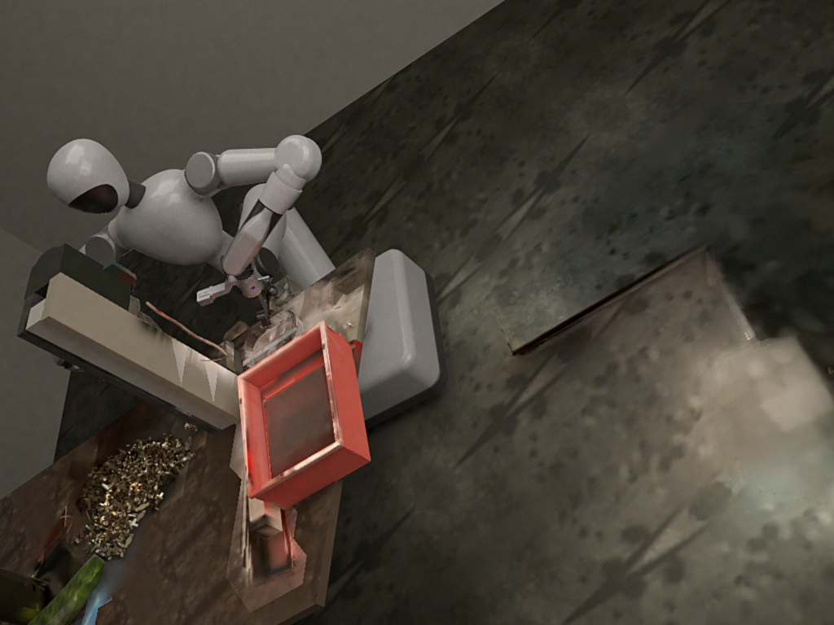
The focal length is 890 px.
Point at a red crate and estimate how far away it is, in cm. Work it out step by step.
Pixel: (313, 452)
Edge pixels: (286, 344), (312, 493)
Span in pixels = √((312 − 286)² + (493 − 344)²) = 151 px
True span ≈ 41.7 cm
Distance from the camera = focal length × true span / span in pixels = 890 × 41.7 / 151 = 245.8 cm
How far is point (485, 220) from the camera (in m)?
3.574
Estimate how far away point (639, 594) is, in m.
2.465
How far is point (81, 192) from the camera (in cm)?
236.6
